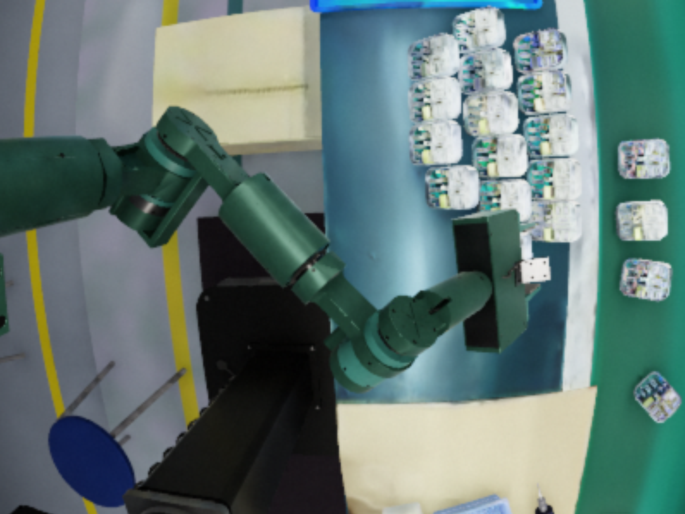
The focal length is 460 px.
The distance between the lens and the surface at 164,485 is 55 cm.
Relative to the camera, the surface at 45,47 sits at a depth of 149 cm.
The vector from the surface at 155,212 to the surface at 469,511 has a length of 66 cm.
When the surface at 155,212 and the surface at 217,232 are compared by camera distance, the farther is the surface at 217,232.
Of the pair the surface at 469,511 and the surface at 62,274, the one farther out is the surface at 62,274.
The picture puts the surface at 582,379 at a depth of 68 cm.
